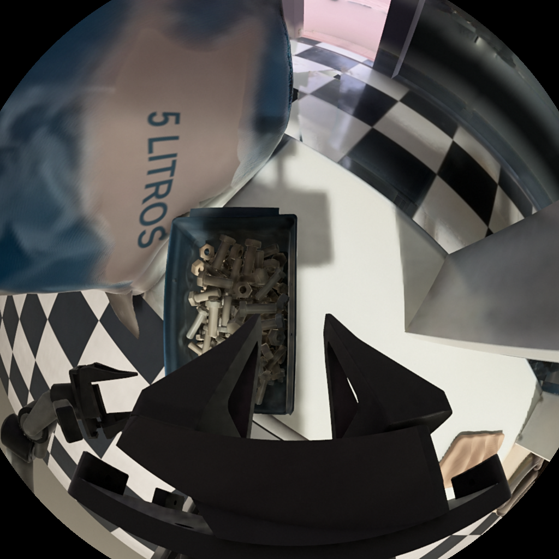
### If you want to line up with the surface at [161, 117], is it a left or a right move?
Should be left.

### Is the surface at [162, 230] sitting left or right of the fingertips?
Left.

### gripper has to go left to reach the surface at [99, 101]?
Yep.

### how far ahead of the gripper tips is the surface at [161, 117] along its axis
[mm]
51 mm along the approach axis.

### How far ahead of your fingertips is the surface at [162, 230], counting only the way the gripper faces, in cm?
Roughly 7.1 cm.

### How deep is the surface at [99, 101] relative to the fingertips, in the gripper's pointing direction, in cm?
Around 0.9 cm to go.

